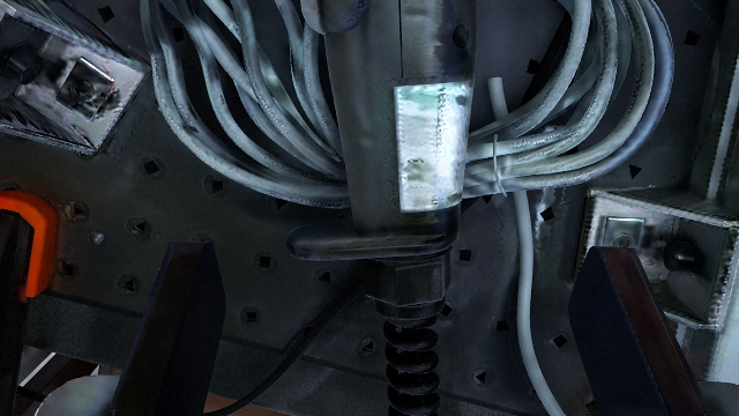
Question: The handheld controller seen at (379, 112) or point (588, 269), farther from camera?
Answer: The handheld controller seen at (379, 112).

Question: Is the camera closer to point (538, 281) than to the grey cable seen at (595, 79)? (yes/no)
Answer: No.

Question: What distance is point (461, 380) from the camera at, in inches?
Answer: 9.7 in.

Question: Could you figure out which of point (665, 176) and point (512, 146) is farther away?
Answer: Point (665, 176).

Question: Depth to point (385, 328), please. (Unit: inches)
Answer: 7.8 in.

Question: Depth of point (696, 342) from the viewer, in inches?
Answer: 8.2 in.

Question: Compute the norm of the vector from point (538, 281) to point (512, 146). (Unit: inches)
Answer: 2.8 in.

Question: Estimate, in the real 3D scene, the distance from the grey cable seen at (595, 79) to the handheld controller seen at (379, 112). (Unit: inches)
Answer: 3.2 in.

